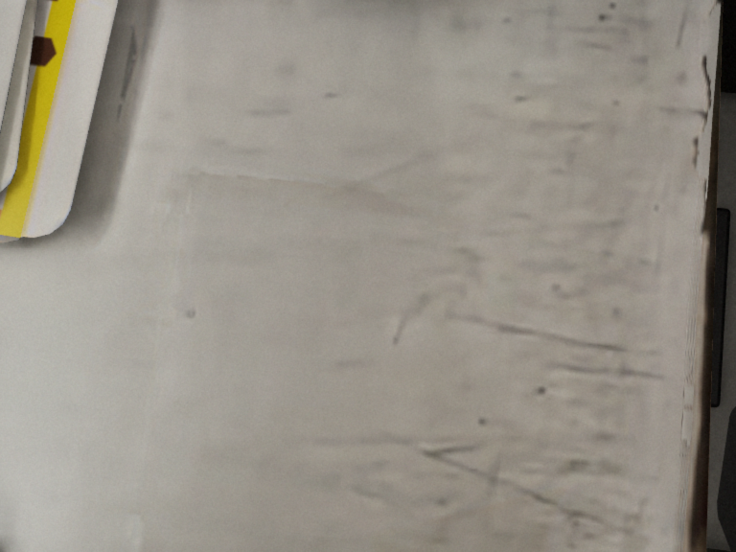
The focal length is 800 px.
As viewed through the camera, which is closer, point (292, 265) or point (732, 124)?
point (292, 265)

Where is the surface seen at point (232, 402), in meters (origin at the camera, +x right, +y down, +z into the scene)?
(-0.042, 0.040, 0.251)

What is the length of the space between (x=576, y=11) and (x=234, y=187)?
12.6cm

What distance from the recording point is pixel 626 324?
0.248 m

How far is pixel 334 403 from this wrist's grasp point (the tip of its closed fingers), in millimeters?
158

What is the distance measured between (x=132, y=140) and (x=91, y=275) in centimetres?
4.6

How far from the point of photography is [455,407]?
0.247 metres

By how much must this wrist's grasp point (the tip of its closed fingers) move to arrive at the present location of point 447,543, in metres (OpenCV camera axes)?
(0.028, 0.059, 0.148)

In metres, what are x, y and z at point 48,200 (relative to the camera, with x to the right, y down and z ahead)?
(-0.099, -0.023, 0.249)

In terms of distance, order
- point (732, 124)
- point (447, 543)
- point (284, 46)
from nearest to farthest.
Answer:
point (447, 543)
point (284, 46)
point (732, 124)

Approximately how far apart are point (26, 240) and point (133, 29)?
0.259ft

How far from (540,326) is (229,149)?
0.115m

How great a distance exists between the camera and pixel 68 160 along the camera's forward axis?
25.0 cm

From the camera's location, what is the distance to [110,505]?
248 millimetres

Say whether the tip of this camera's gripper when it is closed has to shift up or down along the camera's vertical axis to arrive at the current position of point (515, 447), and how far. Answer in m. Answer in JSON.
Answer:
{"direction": "down", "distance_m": 0.031}

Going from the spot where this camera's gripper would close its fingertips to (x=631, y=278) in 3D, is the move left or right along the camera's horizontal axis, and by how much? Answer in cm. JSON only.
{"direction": "right", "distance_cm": 8.6}

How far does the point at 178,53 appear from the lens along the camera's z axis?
10.60 inches

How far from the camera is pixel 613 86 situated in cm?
25.9

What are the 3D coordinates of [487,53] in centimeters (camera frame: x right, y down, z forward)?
(3.9, -7.3, 26.3)

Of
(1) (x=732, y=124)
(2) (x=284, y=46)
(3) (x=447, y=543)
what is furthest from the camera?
(1) (x=732, y=124)

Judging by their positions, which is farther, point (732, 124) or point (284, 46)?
point (732, 124)

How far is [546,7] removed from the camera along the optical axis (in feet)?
0.868

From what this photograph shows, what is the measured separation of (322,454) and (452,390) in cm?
4.5

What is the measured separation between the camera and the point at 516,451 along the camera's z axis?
0.800ft

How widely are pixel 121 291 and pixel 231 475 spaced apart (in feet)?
0.224

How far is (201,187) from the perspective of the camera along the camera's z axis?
0.262 m
